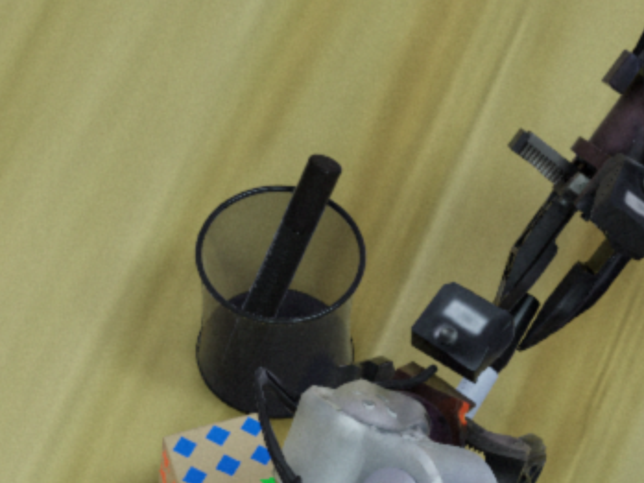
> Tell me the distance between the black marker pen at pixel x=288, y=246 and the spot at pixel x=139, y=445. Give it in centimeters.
13
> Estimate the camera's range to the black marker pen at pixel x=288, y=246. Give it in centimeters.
253
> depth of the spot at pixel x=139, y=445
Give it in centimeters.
255
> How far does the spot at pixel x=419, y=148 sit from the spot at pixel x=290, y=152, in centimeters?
7
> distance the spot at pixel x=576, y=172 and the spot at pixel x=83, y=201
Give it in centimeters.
35
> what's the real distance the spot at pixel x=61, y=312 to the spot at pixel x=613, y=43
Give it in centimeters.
35
